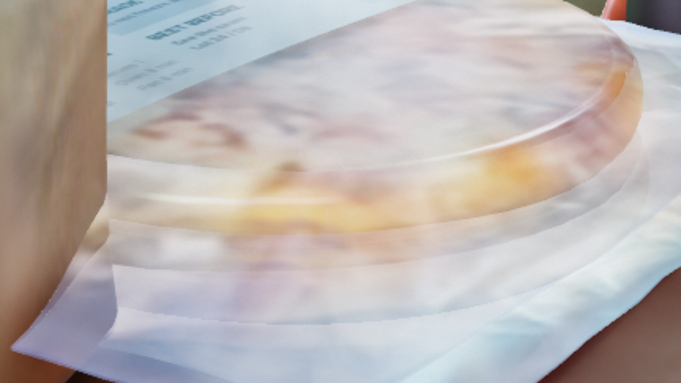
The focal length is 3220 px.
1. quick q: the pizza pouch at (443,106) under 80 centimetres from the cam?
Yes
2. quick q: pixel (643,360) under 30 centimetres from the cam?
No
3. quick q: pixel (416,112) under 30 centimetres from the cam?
No
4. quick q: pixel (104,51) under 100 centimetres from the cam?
Yes
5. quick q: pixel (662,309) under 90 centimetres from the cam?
Yes
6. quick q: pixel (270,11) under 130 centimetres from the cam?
Yes
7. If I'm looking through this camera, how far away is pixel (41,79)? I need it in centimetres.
The camera is separated from pixel (41,79) by 52.4 centimetres.
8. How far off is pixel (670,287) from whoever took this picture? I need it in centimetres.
From the viewpoint of this photo, pixel (670,287) is 61.1 centimetres away.
